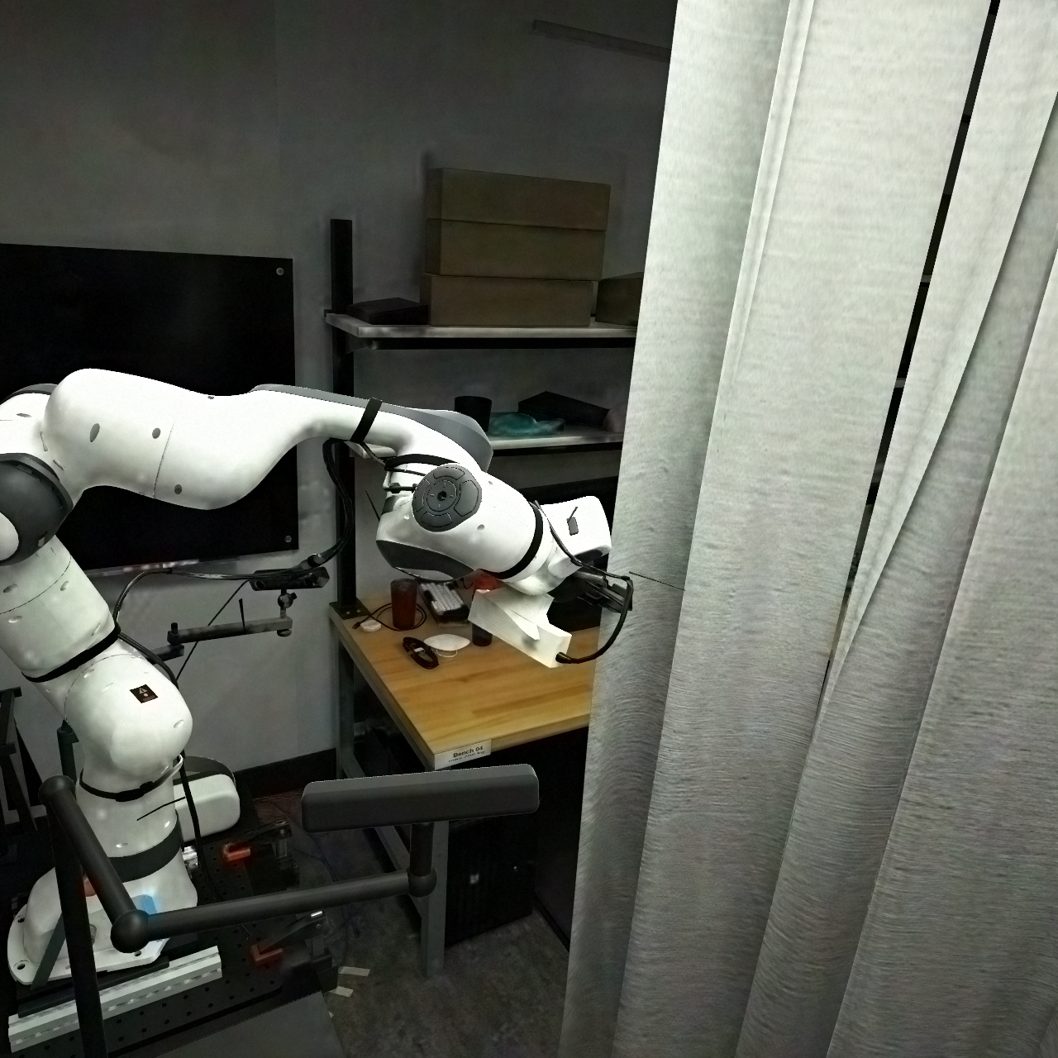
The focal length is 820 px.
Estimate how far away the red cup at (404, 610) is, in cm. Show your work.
Real size ~ 16.1 cm
Edge pixels: (404, 578), (404, 629)
Size in the image = 629 - 578 = 51 px
Distance = focal length * real size / size in the image = 820 * 16.1 / 51 = 258.9 cm
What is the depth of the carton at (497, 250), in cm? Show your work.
Real size ~ 54.6 cm
Edge pixels: (424, 247), (603, 256)
Size in the image = sqrt((603 - 424)**2 + (256 - 247)**2) = 179 px
Distance = focal length * real size / size in the image = 820 * 54.6 / 179 = 250.1 cm
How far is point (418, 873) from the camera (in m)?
0.626
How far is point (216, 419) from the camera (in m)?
0.765
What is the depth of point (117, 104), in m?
2.051
